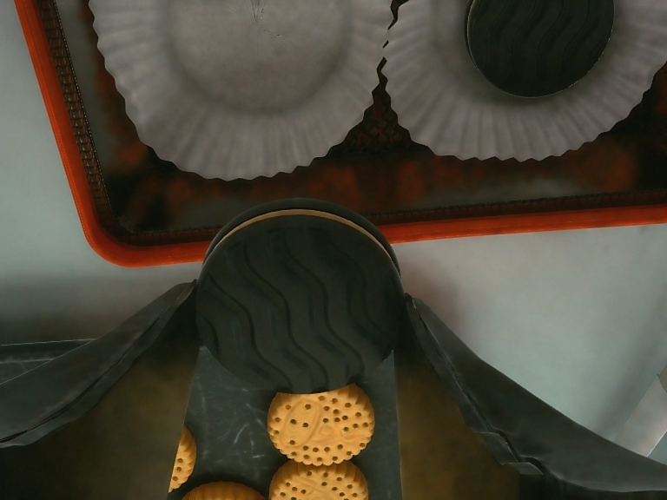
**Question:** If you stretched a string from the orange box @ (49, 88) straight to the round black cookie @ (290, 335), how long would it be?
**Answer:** 91 mm

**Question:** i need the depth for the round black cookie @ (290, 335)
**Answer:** It's about 143 mm away.

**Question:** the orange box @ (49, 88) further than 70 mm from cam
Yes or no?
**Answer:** yes

